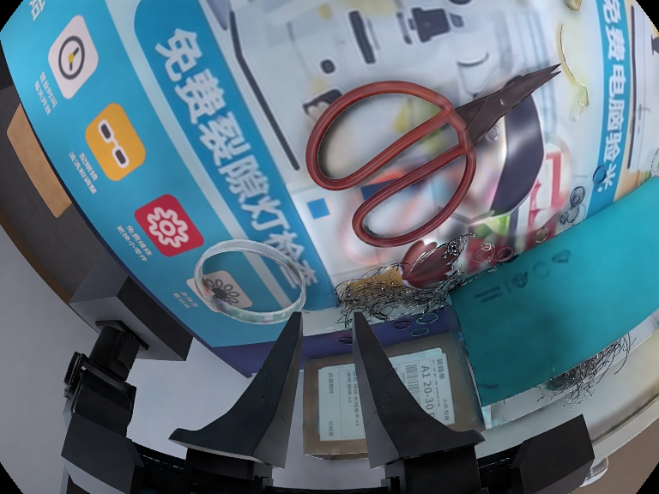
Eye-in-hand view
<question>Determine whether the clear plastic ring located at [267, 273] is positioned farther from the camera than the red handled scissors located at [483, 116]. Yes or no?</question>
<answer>yes</answer>
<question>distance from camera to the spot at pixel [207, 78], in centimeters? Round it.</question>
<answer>11 cm</answer>
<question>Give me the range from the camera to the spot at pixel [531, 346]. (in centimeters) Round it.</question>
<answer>14 cm</answer>
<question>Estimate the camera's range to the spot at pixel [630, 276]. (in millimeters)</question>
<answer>110 mm</answer>
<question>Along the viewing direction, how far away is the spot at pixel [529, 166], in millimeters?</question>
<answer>138 mm</answer>
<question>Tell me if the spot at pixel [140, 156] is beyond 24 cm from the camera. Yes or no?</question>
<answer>no</answer>
